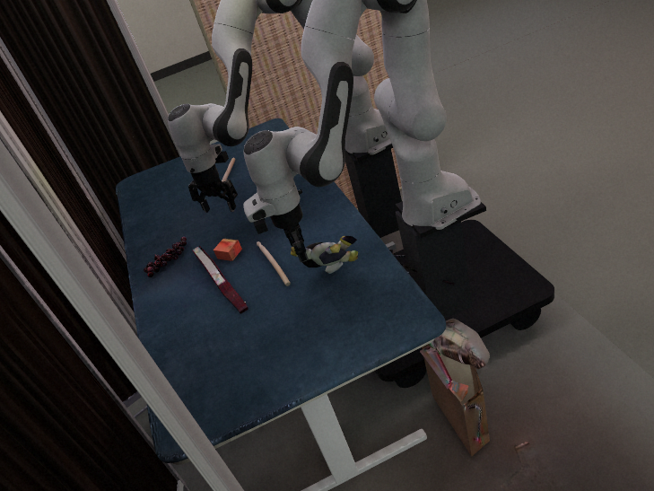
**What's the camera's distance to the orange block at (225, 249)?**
5.6 feet.

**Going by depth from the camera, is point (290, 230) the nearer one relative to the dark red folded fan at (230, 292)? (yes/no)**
yes

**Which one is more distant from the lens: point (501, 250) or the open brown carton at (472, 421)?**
That would be point (501, 250).

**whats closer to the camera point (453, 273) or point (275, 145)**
Point (275, 145) is nearer.

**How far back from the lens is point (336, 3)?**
It's roughly 3.8 feet from the lens.

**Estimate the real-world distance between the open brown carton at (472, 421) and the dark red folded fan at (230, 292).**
About 2.7 feet apart.

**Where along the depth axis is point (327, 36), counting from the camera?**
Looks like 3.8 feet.

